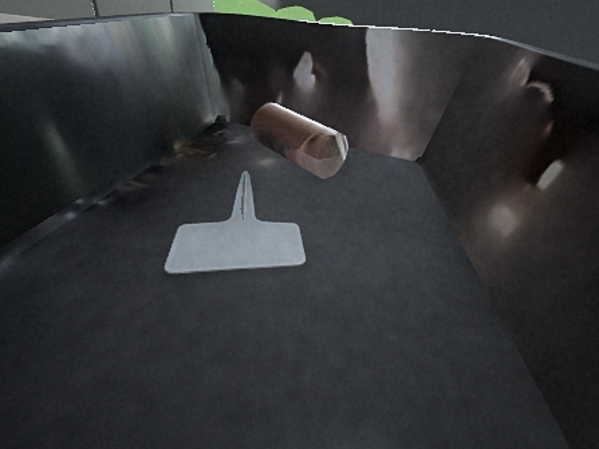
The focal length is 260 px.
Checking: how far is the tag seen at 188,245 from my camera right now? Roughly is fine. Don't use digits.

Fourteen centimetres.

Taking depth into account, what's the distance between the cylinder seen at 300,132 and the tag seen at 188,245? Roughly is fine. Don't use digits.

Twelve centimetres.

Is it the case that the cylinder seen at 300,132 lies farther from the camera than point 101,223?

Yep.

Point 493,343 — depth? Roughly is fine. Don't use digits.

Eleven centimetres.

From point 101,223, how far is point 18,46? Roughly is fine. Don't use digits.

Eight centimetres.

